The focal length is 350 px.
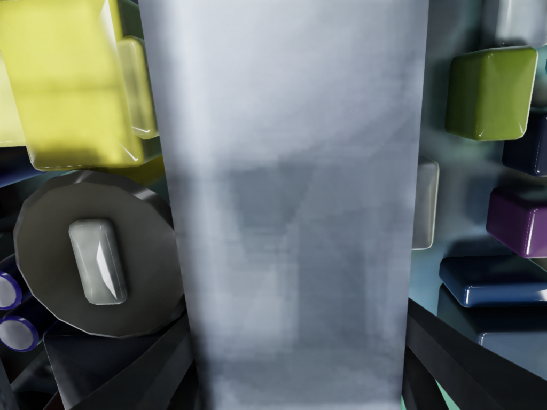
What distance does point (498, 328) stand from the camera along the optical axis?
125 mm

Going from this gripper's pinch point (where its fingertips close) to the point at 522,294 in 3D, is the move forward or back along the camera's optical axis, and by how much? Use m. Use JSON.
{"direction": "forward", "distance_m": 0.020}

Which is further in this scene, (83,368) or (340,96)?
(83,368)

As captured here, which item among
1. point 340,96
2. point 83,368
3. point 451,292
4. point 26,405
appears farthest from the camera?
point 26,405

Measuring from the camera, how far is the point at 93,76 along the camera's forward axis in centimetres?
9.2

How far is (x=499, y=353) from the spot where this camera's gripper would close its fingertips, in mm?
79

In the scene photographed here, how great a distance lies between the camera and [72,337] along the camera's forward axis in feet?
0.394

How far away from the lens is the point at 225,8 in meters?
0.068

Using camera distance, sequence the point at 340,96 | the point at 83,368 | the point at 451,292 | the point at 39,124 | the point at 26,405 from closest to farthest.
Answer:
the point at 340,96
the point at 39,124
the point at 83,368
the point at 451,292
the point at 26,405

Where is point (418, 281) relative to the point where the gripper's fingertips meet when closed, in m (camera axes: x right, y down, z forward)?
(0.058, 0.000, 0.045)

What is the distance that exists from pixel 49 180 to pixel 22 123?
0.056 feet

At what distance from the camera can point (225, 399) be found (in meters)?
0.099

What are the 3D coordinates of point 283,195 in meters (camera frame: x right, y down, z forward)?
(0.002, -0.002, 0.079)

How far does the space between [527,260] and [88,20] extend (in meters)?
0.177

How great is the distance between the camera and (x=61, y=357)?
12.2cm

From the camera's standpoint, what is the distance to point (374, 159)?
7.6 cm

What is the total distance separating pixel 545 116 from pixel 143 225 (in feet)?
0.439

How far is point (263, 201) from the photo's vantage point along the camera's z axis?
8.0cm

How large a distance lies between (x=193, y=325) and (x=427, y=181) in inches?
3.63

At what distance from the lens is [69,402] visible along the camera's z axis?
129 millimetres

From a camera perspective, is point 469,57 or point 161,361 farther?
point 469,57

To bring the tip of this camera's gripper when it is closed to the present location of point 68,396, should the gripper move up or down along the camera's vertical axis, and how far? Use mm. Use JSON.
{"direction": "down", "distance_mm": 36}

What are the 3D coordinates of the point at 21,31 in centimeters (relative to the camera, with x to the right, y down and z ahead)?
(-6.5, -4.5, 8.9)

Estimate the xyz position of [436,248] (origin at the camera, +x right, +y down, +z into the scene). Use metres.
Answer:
(0.071, 0.019, 0.151)

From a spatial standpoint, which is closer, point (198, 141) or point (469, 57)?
point (198, 141)

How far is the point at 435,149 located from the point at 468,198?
0.026 metres

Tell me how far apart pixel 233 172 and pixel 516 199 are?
0.361ft
